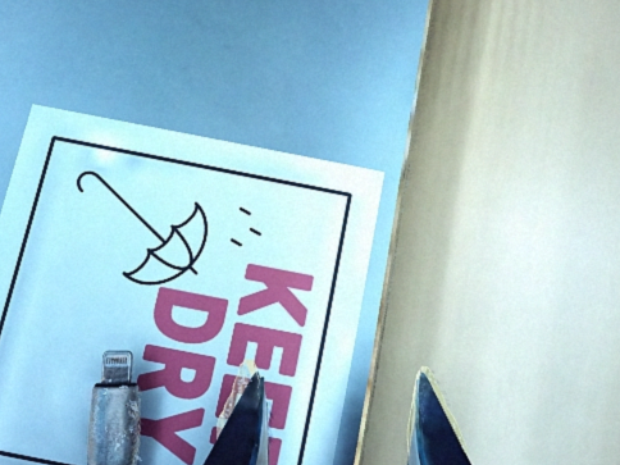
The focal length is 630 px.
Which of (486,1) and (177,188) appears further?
(486,1)

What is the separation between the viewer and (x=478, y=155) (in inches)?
7.09

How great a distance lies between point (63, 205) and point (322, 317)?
6.9 cm

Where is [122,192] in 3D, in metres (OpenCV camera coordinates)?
(-0.046, -0.010, 0.158)

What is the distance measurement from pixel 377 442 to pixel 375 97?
0.297ft

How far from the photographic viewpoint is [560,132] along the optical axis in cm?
18.1

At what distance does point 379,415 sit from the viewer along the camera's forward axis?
16.7 centimetres

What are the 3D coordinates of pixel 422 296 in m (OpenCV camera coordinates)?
(0.031, 0.018, 0.173)

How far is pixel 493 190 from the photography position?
178 mm

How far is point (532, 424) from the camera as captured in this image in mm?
166

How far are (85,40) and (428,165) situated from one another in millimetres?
98

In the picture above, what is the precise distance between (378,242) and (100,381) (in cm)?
7.3

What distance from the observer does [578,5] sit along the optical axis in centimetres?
18.8

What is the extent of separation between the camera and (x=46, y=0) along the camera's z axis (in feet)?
0.55

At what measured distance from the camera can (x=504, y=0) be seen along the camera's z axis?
18.9 centimetres

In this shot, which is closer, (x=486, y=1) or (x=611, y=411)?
(x=611, y=411)

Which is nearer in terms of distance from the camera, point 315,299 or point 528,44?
point 315,299
